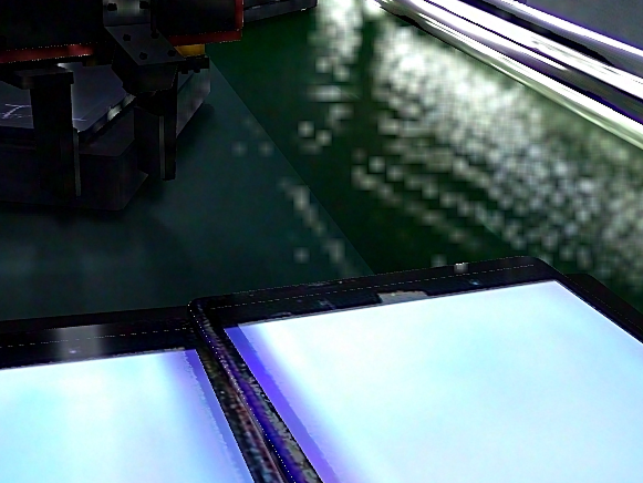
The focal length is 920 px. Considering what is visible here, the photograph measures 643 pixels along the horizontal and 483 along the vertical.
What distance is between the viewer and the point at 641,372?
329 mm

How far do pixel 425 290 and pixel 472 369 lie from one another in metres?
0.06

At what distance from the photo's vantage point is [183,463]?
0.26 metres

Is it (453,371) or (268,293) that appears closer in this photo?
(453,371)

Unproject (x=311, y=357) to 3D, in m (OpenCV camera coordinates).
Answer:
(-0.003, 0.040, 0.321)

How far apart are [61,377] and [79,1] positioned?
0.21 m

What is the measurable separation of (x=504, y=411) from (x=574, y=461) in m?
0.03

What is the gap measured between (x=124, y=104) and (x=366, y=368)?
31.6cm

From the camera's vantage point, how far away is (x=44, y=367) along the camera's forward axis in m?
0.30

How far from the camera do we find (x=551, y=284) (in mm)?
390

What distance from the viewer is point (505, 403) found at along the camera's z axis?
0.30m

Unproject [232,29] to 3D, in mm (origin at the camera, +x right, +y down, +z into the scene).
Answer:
(-49, -116, 505)

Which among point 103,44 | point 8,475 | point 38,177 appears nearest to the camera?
point 8,475

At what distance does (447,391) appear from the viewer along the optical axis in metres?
0.31

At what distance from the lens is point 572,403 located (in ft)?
1.01

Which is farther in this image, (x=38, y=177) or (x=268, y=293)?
(x=38, y=177)

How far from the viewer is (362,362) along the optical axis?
0.32 m
